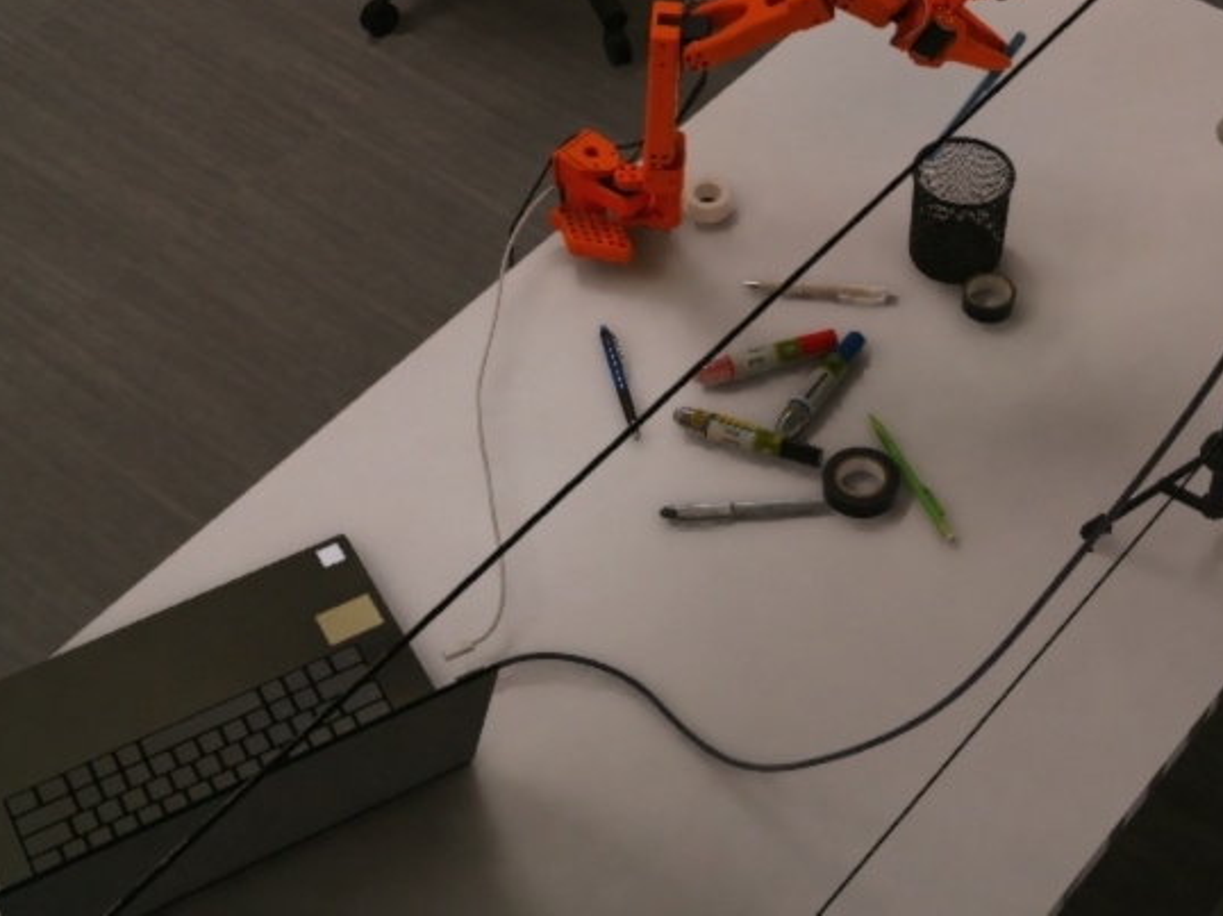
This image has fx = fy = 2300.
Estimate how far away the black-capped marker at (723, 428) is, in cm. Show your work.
Actual size ≈ 9.7 cm
Edges: (673, 414), (781, 445)
Size in the image = √((781 - 673)² + (445 - 414)²) = 112 px
Distance from the camera = focal length · actual size / size in the image = 2300 · 9.7 / 112 = 199.2 cm
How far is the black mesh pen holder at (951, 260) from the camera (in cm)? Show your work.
Actual size ≈ 13.1 cm
Edges: (959, 283), (965, 136)
Size in the image = √((965 - 959)² + (283 - 136)²) = 147 px
Distance from the camera = focal length · actual size / size in the image = 2300 · 13.1 / 147 = 205.0 cm
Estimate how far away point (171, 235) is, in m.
3.164
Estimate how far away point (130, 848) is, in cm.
145.3
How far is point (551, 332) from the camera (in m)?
2.031
